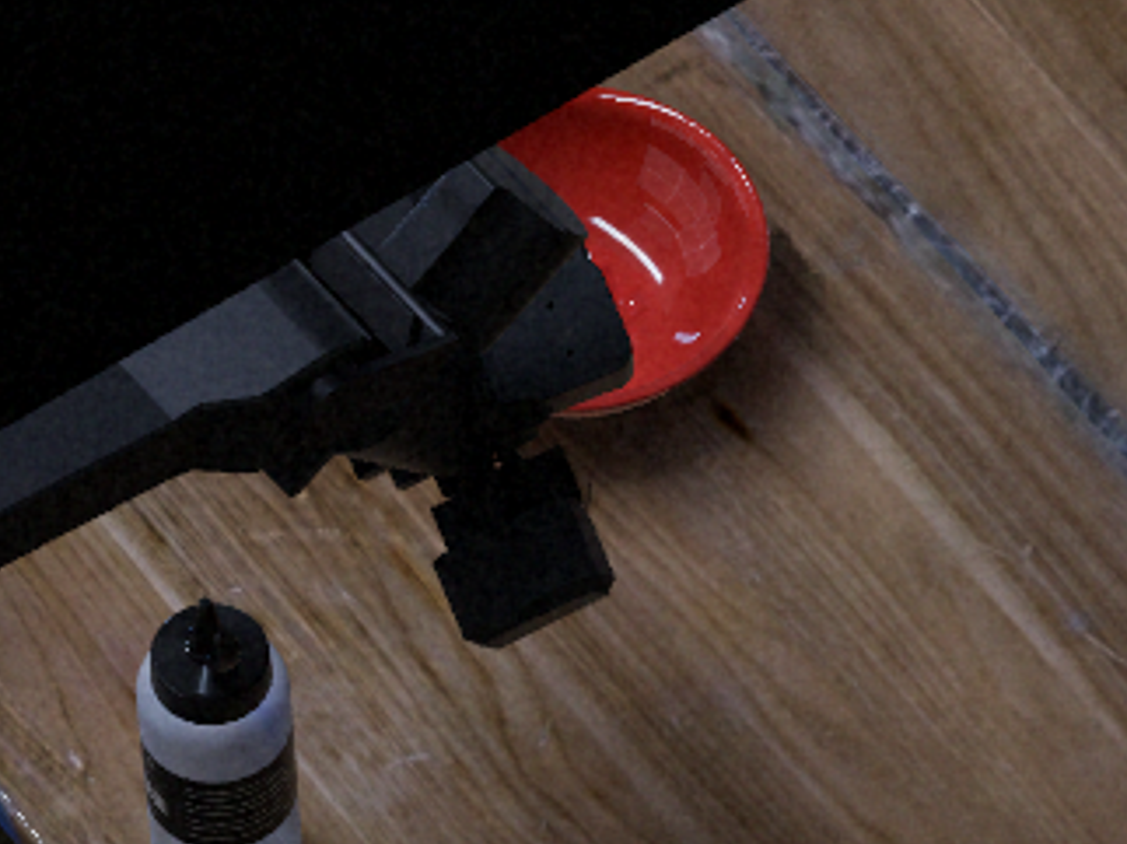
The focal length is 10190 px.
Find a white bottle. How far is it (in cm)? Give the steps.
Pixel: (250, 842)
Edges: (147, 791), (296, 780)
Span in pixels = sqrt((296 - 147)^2 + (791 - 780)^2) = 149 px
Actual span: about 6.0 cm
Depth = focal length * actual span / span in pixels = 10190 * 6.0 / 149 = 410.3 cm
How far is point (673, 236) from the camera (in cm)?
432.6
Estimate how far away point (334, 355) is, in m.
3.820
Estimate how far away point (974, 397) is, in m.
4.311
